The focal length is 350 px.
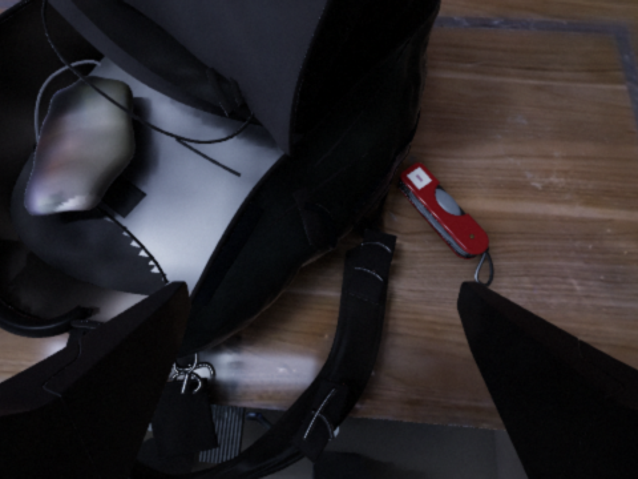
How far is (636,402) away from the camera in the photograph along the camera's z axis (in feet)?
0.202

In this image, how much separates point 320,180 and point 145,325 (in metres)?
0.221

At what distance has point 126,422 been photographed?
0.081m

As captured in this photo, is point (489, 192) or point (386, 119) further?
point (489, 192)

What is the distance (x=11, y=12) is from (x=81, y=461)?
0.434m

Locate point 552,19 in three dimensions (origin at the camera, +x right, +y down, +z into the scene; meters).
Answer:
(0.309, -0.292, 0.475)

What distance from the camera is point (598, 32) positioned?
1.540 ft

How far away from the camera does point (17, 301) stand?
297 millimetres

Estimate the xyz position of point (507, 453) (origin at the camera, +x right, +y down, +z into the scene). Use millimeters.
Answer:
(542, 616, 1031)

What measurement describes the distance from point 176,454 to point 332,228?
0.236 meters

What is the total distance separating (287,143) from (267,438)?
0.813ft

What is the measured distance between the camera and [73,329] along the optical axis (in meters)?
0.278

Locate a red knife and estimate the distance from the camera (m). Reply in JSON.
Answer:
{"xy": [460, 240], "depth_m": 0.353}

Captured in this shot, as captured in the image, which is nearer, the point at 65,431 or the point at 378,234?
the point at 65,431

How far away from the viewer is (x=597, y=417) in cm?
6.5

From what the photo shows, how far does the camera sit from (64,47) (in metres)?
0.371

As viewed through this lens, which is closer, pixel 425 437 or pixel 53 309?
pixel 53 309

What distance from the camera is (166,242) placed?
32.4 cm
